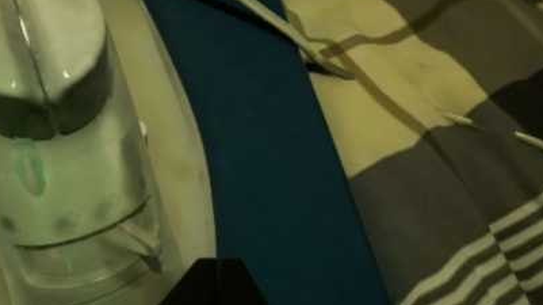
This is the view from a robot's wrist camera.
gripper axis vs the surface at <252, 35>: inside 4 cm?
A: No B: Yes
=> B
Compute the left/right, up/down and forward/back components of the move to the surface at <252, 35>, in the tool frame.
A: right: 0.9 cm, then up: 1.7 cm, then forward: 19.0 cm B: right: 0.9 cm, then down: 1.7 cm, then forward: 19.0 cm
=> A
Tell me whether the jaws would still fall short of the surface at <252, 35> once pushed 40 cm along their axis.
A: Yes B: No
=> B
